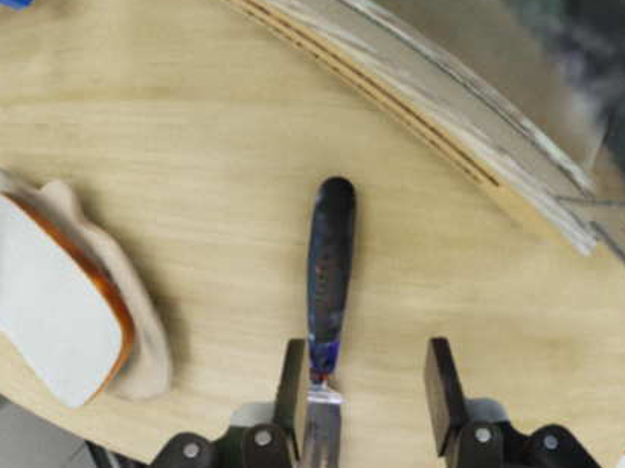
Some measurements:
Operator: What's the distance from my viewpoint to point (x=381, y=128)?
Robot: Depth: 19.1 cm.
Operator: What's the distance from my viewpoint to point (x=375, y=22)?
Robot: Depth: 9.4 cm.
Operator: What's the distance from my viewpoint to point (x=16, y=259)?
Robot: Depth: 20.1 cm.
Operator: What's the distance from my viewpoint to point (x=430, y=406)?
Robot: Depth: 11.3 cm.
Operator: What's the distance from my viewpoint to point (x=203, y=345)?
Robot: Depth: 23.0 cm.
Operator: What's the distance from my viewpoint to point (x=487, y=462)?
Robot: Depth: 7.1 cm.
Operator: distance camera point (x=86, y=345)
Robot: The camera is 20.2 cm from point (x=86, y=345).
